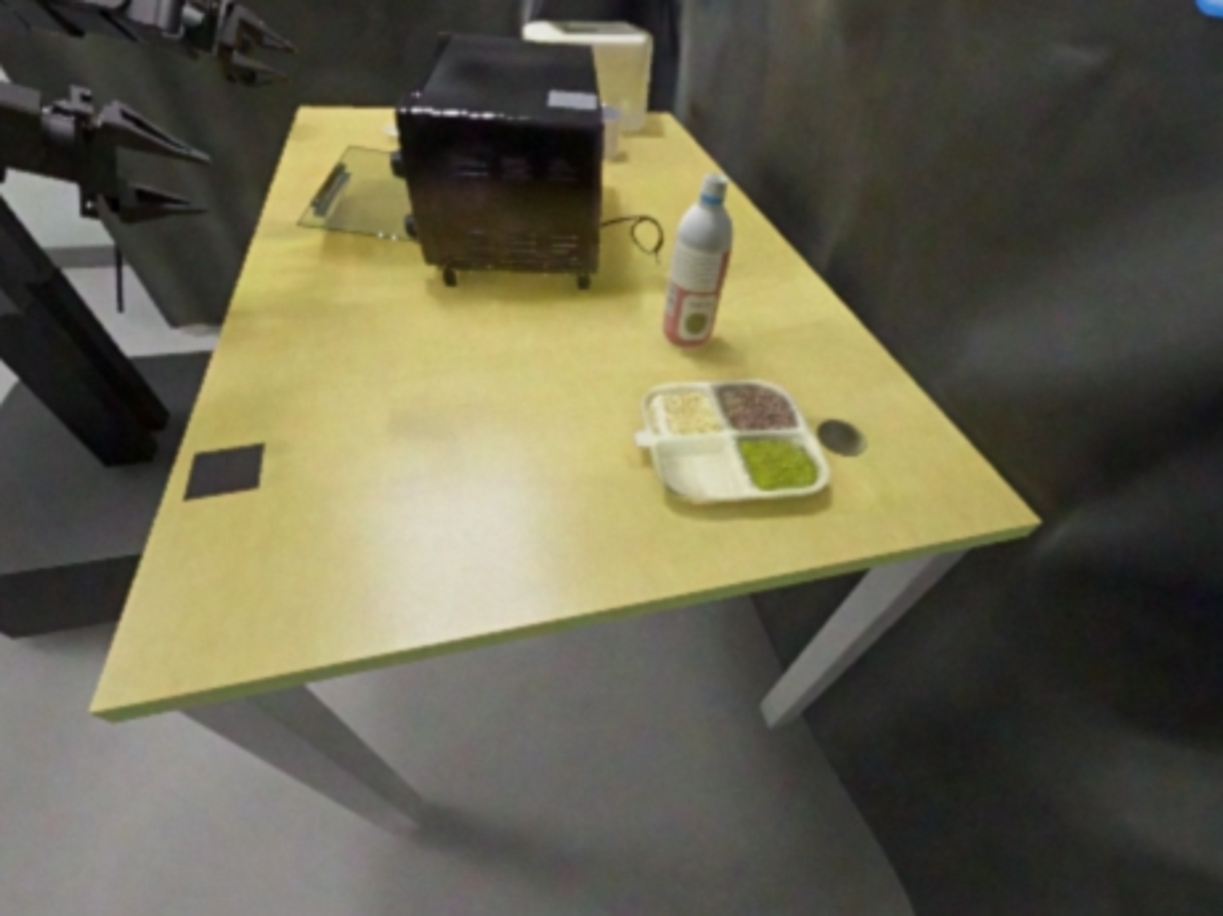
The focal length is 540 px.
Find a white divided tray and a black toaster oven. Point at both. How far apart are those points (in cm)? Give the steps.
White divided tray: at (765, 442), depth ≈ 56.9 cm
Black toaster oven: at (460, 173), depth ≈ 62.5 cm
Gap across the image ≈ 46.0 cm
Depth gap = 62.5 − 56.9 = 5.6 cm
Straight-line distance = √(gap across the image² + depth gap²) = √(46.0² + 5.6²) = 46.3 cm
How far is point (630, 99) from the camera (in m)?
1.123
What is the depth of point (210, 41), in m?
0.897
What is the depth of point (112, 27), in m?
0.902
